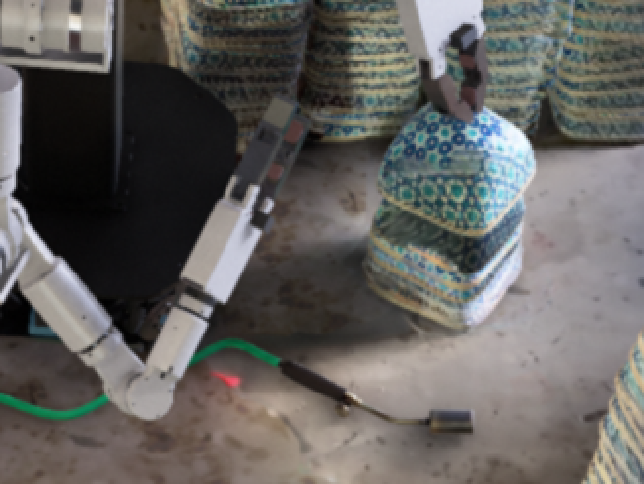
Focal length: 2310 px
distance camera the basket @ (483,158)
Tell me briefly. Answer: 3.68 metres, roughly.
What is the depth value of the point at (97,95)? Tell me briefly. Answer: Estimated at 3.54 metres.
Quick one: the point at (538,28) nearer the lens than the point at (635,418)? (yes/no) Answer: No.
